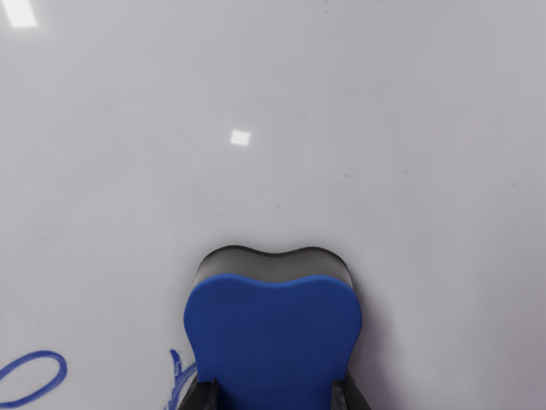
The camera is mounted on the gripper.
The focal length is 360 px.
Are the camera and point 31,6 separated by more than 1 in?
Yes

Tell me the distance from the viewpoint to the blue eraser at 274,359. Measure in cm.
8.1 cm

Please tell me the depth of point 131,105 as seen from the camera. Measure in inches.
3.4 in

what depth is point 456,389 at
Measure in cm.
10.3 cm

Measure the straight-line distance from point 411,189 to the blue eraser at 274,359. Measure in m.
0.054 m

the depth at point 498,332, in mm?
100 mm

